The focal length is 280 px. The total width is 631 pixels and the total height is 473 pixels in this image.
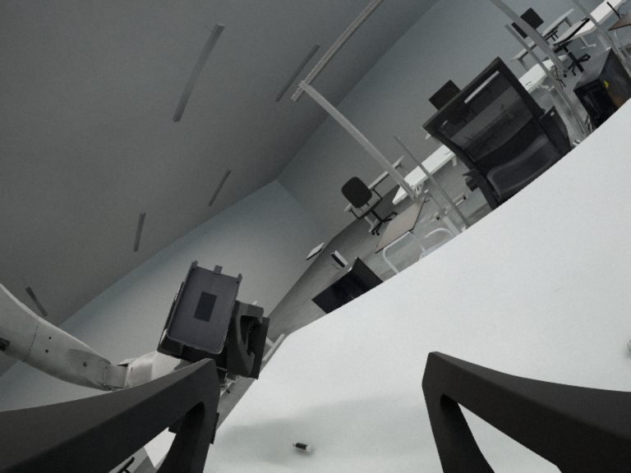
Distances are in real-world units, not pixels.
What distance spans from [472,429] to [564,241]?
0.789 ft

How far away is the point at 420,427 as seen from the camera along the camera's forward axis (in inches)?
9.02

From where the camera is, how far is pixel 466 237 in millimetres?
491

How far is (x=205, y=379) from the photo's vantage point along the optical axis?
7.1cm

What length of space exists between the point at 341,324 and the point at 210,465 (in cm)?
45.4

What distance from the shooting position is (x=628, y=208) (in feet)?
0.570

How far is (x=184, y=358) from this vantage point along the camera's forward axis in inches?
9.14

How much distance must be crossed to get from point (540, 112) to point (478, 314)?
1.076 m

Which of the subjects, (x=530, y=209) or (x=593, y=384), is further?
(x=530, y=209)

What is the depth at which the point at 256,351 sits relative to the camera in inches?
10.15

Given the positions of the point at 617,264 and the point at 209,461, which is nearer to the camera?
the point at 617,264

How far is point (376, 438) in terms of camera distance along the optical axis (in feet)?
0.845

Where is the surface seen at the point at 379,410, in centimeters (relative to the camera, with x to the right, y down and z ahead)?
(7.9, 21.5, 30.0)

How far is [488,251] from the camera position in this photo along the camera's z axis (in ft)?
1.282

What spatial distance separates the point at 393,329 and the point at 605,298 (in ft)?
1.099

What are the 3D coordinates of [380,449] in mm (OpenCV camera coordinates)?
(70, 227, 238)

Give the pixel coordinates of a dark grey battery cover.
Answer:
[218,296]

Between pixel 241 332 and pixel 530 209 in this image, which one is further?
pixel 530 209
